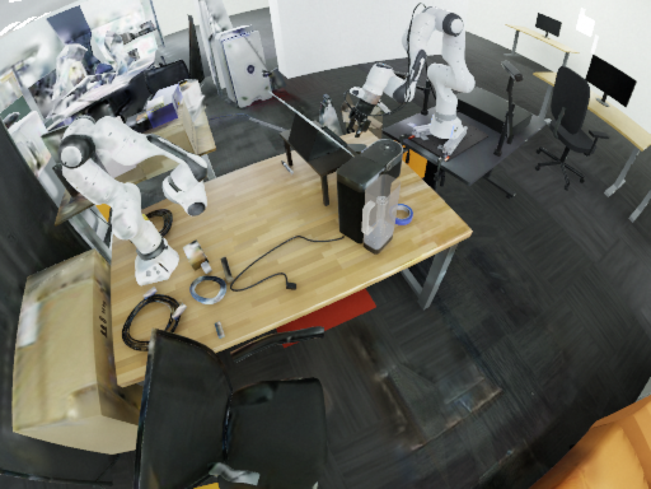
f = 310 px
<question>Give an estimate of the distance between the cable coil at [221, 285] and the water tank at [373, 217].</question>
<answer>0.612m</answer>
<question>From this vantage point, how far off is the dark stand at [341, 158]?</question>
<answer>1.243m</answer>
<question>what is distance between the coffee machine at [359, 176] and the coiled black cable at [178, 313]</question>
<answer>0.817m</answer>
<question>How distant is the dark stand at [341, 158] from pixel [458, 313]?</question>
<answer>1.205m</answer>
